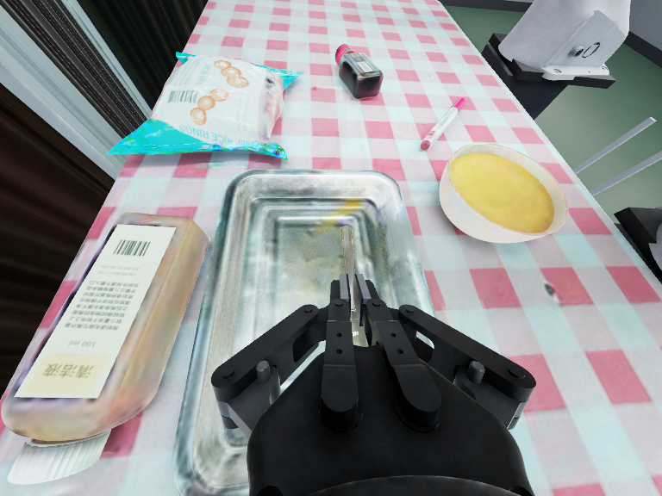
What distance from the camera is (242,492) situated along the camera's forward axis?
114 millimetres

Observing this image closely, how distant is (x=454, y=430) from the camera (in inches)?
2.49

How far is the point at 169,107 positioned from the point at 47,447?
0.956ft

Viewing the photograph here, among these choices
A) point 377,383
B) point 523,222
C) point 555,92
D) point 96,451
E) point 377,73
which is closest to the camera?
point 377,383

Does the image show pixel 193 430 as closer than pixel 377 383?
No

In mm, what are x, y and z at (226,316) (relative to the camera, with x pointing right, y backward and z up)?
(-84, -165, -55)

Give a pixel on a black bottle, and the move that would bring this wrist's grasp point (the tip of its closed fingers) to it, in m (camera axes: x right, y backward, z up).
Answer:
(352, 75), offset (0.017, -0.149, 0.295)

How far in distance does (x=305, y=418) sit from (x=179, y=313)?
15.0 cm

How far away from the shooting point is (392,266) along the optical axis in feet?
0.669

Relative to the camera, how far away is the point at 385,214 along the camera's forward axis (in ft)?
0.736

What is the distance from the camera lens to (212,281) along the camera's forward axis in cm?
16.3

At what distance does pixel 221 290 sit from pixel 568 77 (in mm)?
717

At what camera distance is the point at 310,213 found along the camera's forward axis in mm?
226

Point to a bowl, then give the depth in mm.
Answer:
(477, 199), 202 mm

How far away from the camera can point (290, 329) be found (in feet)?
0.337

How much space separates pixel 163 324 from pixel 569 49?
2.465 ft

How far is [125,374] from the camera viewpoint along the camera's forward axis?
4.80 inches

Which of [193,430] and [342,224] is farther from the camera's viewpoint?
[342,224]

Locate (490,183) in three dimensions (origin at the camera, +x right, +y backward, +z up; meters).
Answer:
(0.166, -0.213, 0.067)
